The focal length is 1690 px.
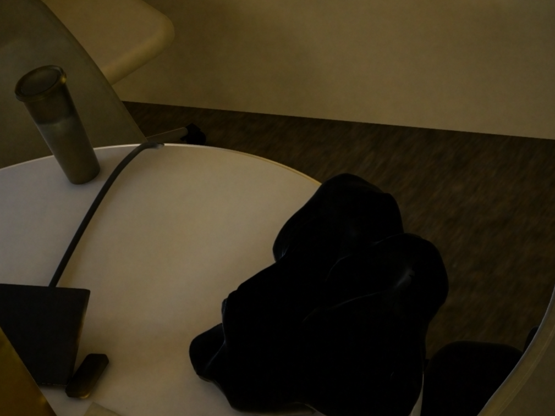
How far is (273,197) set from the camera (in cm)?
275.1

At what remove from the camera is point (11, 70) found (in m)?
3.227

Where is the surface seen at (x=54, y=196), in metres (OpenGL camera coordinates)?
(-0.390, 0.020, -2.952)

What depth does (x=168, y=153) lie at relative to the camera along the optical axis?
2944 millimetres

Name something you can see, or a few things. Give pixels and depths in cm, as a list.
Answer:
- dark cup (81,156): 291.7 cm
- small black block (91,371): 253.8 cm

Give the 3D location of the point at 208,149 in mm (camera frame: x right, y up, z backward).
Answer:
(-119, 102, -2914)

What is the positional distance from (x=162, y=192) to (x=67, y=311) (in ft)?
1.221

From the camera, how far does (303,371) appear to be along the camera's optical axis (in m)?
2.288

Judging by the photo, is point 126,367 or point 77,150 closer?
point 126,367

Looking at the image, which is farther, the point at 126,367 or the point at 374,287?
the point at 126,367

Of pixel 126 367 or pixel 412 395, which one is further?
pixel 126 367

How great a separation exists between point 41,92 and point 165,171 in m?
0.253

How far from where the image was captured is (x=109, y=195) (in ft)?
9.518

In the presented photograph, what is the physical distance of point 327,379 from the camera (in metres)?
2.271

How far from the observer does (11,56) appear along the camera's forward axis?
322.1 centimetres

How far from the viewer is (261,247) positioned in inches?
104.75

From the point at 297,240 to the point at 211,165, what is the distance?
48.1 centimetres

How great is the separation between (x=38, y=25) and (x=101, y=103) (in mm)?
206
